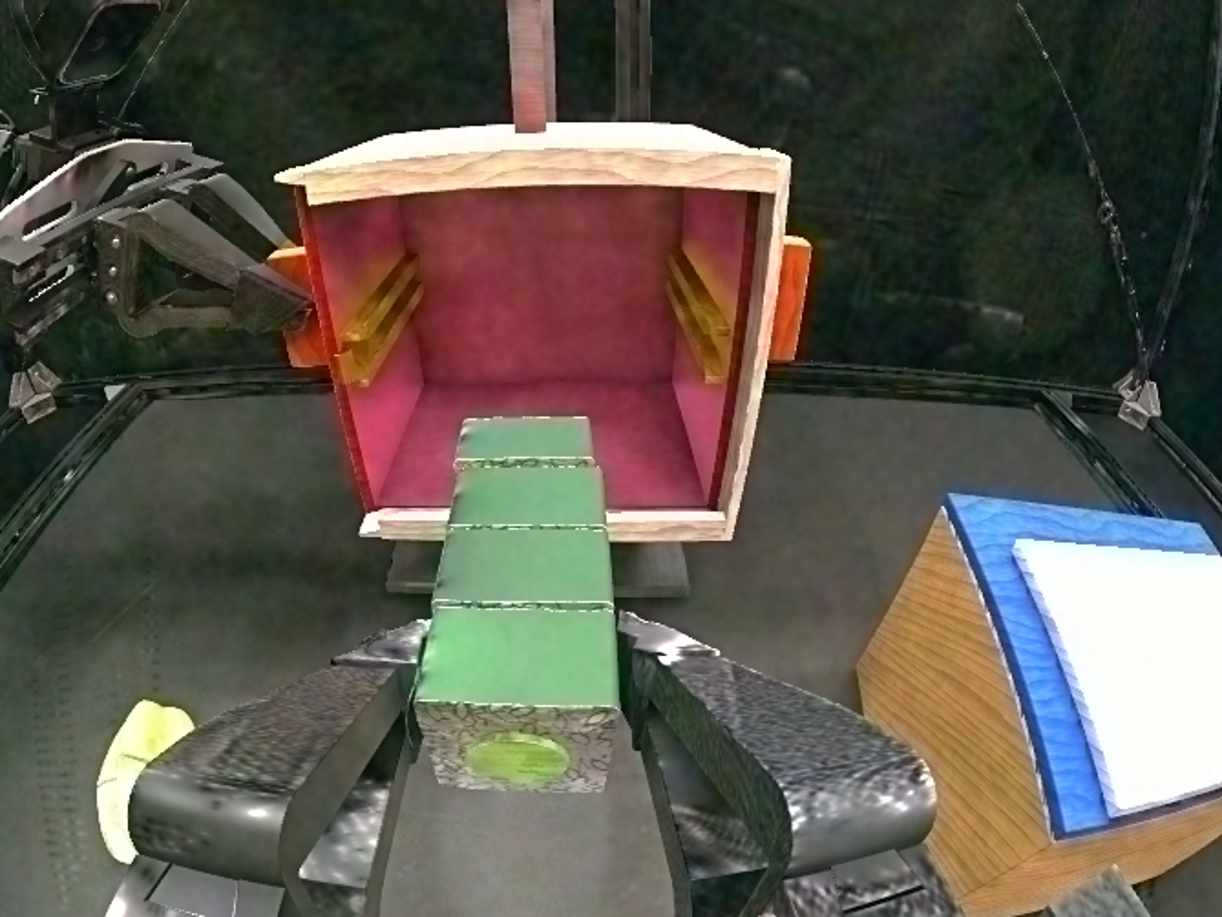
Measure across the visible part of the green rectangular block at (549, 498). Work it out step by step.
Physical span: about 3.5 cm
Edge pixels: (451, 500), (604, 498)
Span in the image = sqrt((604 - 451)^2 + (500 - 498)^2) = 153 px
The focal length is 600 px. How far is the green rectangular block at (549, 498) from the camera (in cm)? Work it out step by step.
Distance from the camera = focal length * physical span / span in the image = 600 * 3.5 / 153 = 13.7 cm
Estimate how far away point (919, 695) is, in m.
0.177
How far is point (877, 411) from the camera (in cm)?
42.0
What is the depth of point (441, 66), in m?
0.331
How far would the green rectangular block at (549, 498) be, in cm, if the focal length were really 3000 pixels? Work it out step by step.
Distance from the camera = focal length * physical span / span in the image = 3000 * 3.5 / 153 = 68.6 cm
